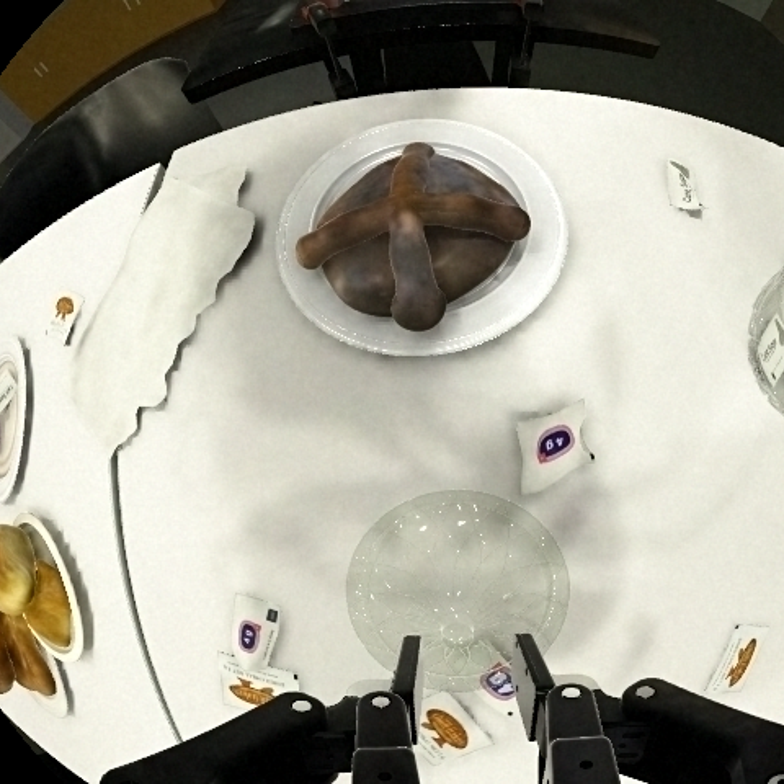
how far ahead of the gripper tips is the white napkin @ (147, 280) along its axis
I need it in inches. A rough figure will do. About 3 inches
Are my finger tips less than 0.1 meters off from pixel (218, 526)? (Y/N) N
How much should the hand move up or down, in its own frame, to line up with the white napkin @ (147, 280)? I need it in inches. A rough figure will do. 8 inches up
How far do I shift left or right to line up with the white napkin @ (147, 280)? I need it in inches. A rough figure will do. 10 inches left
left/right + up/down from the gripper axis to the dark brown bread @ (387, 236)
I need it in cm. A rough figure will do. 4 centimeters left and 19 centimeters up
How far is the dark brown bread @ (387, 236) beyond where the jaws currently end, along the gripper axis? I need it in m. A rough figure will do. About 0.06 meters
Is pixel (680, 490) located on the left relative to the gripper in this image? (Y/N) N
